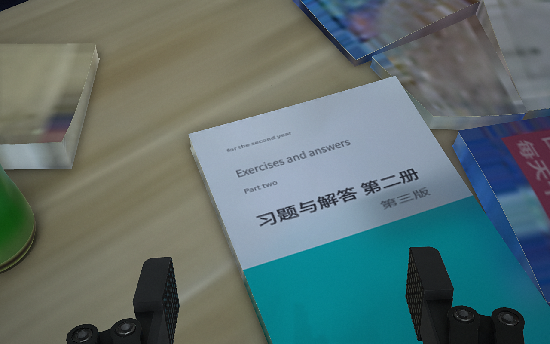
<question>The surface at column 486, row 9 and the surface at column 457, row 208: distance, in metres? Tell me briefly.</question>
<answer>About 0.233 m, straight-line.</answer>
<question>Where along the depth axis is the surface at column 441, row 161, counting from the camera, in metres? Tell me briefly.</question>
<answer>Roughly 0.490 m.</answer>
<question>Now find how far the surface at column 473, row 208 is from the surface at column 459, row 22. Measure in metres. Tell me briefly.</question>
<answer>0.219 m</answer>
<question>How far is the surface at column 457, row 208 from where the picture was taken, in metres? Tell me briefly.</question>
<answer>0.465 m or so.</answer>
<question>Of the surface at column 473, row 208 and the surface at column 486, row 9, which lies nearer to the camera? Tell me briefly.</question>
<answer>The surface at column 473, row 208, I think.</answer>
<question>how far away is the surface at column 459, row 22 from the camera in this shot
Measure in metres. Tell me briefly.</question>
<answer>I'd say 0.596 m.</answer>
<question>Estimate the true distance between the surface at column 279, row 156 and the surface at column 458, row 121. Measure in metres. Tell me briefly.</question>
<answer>Looks like 0.163 m.</answer>
